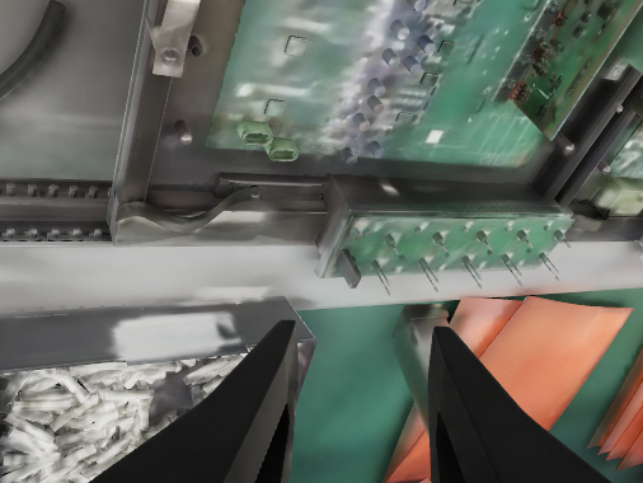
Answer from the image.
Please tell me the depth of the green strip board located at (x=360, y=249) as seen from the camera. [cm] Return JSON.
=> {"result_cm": 34.7}
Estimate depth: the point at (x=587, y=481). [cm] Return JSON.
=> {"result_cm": 6.5}
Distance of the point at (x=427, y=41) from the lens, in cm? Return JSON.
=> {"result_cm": 29.8}
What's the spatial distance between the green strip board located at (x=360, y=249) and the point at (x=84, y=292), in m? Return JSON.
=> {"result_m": 0.143}
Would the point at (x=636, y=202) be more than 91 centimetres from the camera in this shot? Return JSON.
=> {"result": false}
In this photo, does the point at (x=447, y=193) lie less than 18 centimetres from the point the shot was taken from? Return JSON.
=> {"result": false}
